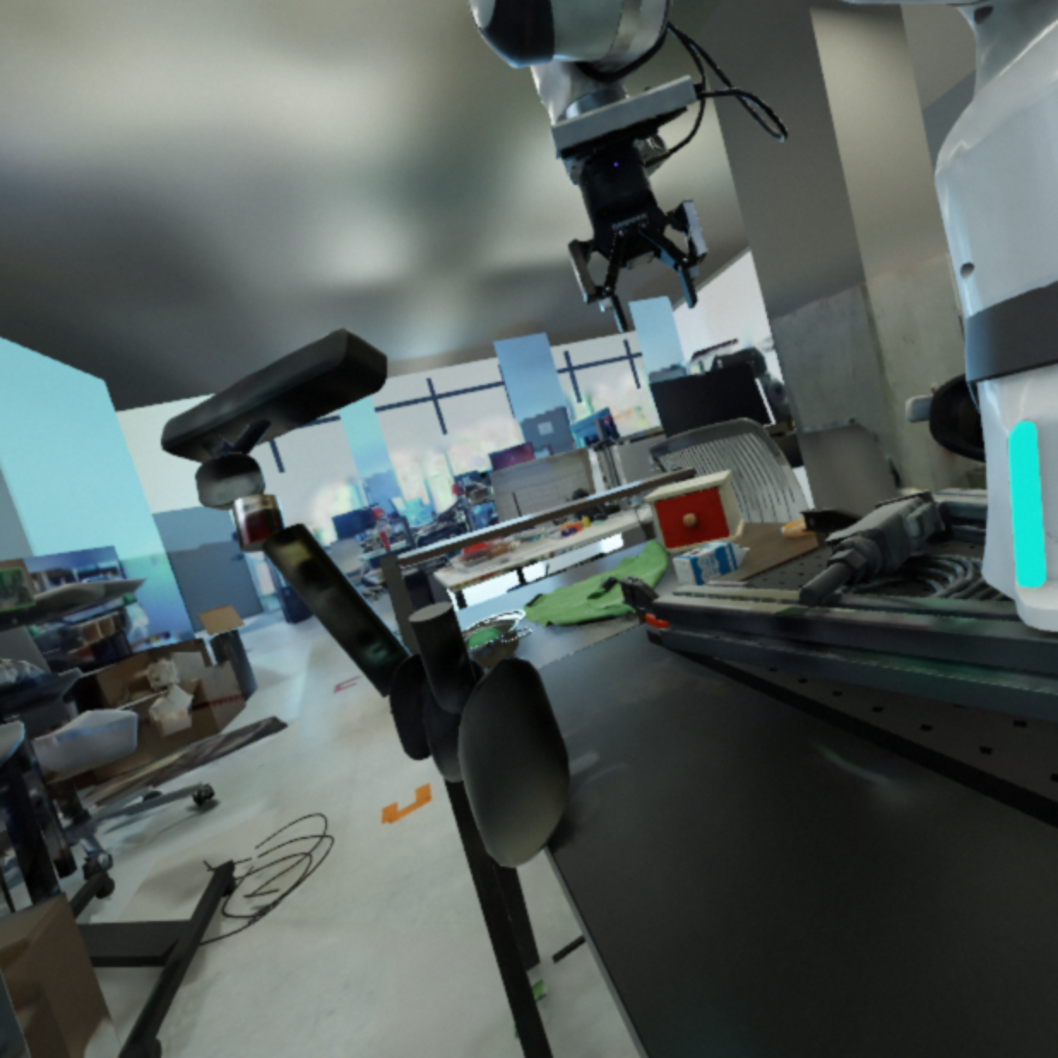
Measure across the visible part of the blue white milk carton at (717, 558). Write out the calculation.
True size ≈ 10.3 cm
Opposite edges: (678, 575), (744, 547)
Size in the image = √((744 - 678)² + (575 - 547)²) = 72 px
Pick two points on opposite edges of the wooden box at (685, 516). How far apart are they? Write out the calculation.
True size ≈ 15.3 cm
Opposite edges: (654, 525), (735, 504)
Size in the image = √((735 - 654)² + (525 - 504)²) = 84 px
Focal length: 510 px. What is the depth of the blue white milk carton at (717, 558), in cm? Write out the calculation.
Distance = focal length · true size / size in the image = 510 · 10.3 / 72 = 73.0 cm
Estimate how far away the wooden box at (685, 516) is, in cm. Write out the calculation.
Distance = focal length · true size / size in the image = 510 · 15.3 / 84 = 92.9 cm
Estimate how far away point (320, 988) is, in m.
1.054
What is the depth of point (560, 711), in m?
0.375
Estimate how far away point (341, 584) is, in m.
0.306
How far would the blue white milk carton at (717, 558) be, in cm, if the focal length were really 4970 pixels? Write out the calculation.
Distance = focal length · true size / size in the image = 4970 · 10.3 / 72 = 711.0 cm
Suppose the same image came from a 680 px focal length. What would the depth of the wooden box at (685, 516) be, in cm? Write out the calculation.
Distance = focal length · true size / size in the image = 680 · 15.3 / 84 = 123.9 cm
